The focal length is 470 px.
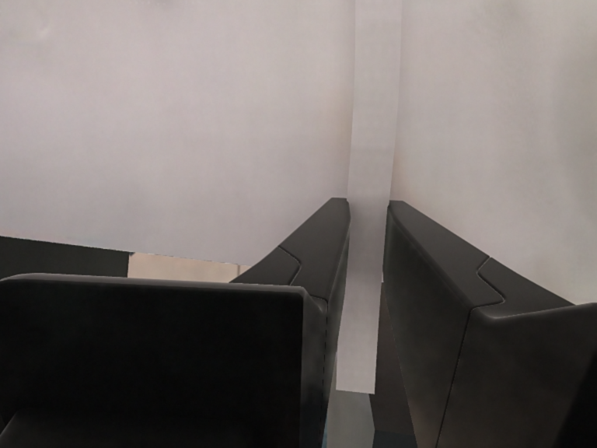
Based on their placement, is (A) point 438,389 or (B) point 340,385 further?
(B) point 340,385

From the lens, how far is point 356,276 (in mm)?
108

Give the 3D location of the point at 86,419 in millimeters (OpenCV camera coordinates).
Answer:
(-20, 18, 44)

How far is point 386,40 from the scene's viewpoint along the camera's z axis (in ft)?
0.317

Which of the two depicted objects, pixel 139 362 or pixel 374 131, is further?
pixel 374 131

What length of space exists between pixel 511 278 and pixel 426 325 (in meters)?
0.015

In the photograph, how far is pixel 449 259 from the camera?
0.244ft

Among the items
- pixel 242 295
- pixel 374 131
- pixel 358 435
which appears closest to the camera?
pixel 242 295

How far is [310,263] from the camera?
7.1cm

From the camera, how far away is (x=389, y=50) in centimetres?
9.7

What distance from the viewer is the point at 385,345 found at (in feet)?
0.764

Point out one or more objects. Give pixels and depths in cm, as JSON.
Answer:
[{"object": "white strip", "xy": [378, 135], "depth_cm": 10.1}]

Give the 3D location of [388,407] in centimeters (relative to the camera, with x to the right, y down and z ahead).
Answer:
(3.2, 6.6, 16.9)

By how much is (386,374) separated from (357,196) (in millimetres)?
119

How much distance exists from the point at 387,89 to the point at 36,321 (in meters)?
0.080

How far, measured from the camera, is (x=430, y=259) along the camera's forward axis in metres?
0.075

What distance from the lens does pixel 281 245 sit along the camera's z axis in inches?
3.07
